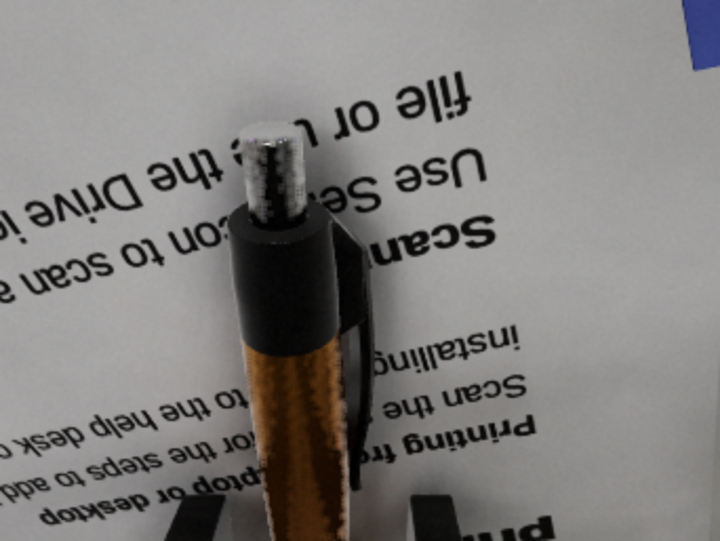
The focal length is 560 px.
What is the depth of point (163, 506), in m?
0.097
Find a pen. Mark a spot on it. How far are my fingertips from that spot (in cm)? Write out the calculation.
Where the fingertips would meet: at (320, 532), depth ≈ 9.8 cm
Pen: at (295, 306), depth ≈ 5.8 cm
Forward = object depth - fingertip depth = 5.8 - 9.8 = -4.0 cm
Right of the fingertips ≈ 0.0 cm
Down from the fingertips ≈ -4.3 cm
Distance = √(forward² + right² + down²) = √((-4.0)² + 0.0² + (-4.3)²) = 5.9 cm
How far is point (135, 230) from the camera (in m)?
0.068
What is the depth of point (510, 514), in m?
0.098
